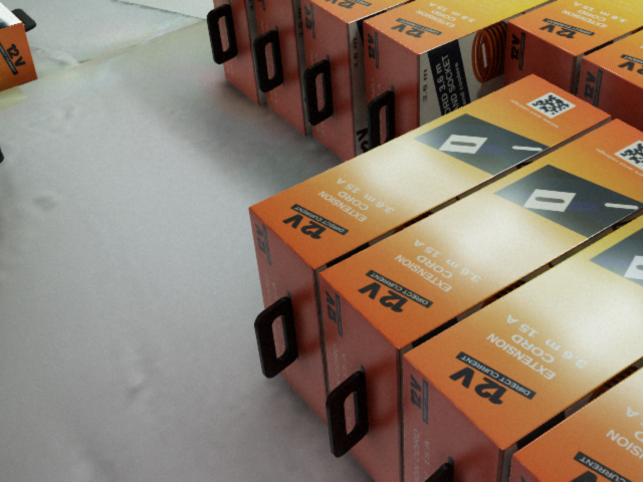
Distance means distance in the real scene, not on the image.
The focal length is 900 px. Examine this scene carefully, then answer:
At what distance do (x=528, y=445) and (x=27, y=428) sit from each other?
252 mm

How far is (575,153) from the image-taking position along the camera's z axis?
38.7 centimetres

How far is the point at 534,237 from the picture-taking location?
1.141 feet

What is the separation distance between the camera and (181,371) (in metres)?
0.44

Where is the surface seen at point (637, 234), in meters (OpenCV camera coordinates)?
(0.120, -0.002, 0.345)

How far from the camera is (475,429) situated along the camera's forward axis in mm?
284

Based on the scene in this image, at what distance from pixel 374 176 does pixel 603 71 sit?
137 mm

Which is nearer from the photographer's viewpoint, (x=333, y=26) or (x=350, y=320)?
(x=350, y=320)

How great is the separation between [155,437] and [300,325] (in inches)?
3.66

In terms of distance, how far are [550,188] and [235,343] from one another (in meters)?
0.18

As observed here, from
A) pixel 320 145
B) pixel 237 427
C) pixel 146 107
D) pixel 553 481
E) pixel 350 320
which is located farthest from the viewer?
pixel 146 107

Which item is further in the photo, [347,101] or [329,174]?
[347,101]

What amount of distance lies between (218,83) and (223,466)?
0.33 m

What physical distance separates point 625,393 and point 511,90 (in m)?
0.18

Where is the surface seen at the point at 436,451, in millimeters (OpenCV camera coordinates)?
(40, 74, 317)

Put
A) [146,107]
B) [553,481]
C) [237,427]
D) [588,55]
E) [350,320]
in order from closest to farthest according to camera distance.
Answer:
[553,481] < [350,320] < [237,427] < [588,55] < [146,107]

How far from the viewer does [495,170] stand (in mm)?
382

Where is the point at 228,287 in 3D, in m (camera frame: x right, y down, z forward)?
(-0.050, 0.025, 0.486)

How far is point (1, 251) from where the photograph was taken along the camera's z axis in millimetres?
524

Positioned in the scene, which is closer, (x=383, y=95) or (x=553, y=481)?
(x=553, y=481)

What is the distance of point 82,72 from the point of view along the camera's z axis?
67.8 cm

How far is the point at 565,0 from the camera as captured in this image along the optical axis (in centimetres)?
49.2

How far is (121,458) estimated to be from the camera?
40.6 cm
